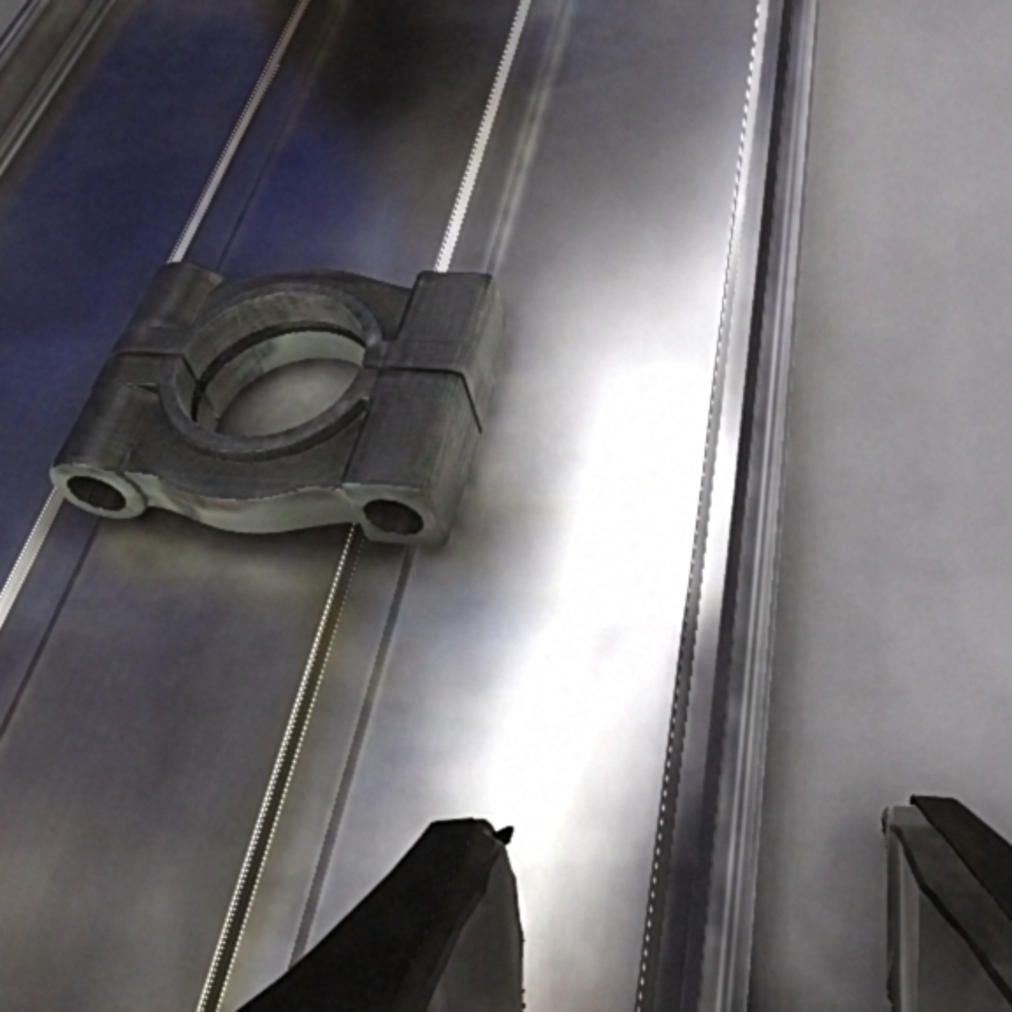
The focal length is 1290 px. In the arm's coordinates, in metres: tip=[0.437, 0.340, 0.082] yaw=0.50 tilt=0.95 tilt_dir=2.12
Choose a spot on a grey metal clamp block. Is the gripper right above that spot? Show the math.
Grey metal clamp block: at (231, 339)
Where the gripper would land: (704, 938)
Gap right in the picture ≈ -0.061 m
Gap up in the picture ≈ 0.082 m
Picture right, in the arm's axes = (cos(yaw), sin(yaw)) = (cos(0.50), sin(0.50)) = (0.878, 0.479)
Picture up, in the arm's axes = (-sin(yaw), cos(yaw)) = (-0.479, 0.878)
Move = gap right × picture right + gap up × picture up = -0.061 × (0.878, 0.479) + 0.082 × (-0.479, 0.878) = (-0.093, 0.043) m
Target = tip + move = (0.437, 0.340) + (-0.093, 0.043) = (0.344, 0.383) m
Distance to move = √((-0.093)² + 0.043²) = 0.102 m
Lined up (within 0.02 m)? 0.102 ≥ 0.02, so no
